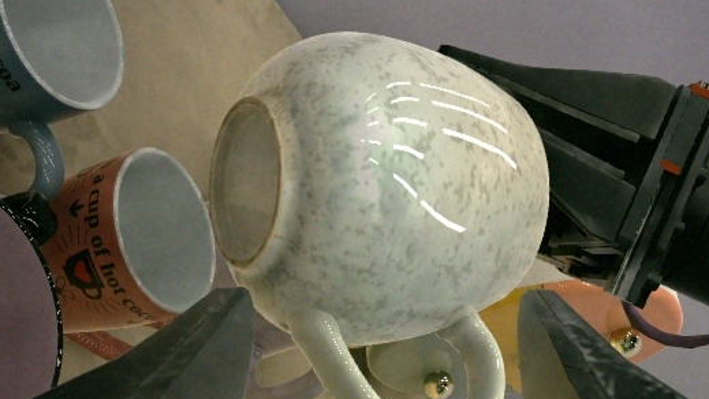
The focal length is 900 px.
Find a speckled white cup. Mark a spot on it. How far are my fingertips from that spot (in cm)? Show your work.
Where the fingertips would meet: at (383, 275), depth ≈ 14.4 cm
Speckled white cup: at (380, 196), depth ≈ 23.9 cm
Ahead = object depth - fingertip depth = 23.9 - 14.4 = 9.5 cm
Right of the fingertips ≈ -0.4 cm
Down from the fingertips ≈ -1.2 cm
Total distance = sqrt(ahead^2 + right^2 + down^2) = sqrt(9.5^2 + (-0.4)^2 + (-1.2)^2) = 9.6 cm
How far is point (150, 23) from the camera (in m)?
0.57
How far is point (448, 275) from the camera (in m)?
0.26
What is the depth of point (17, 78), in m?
0.31
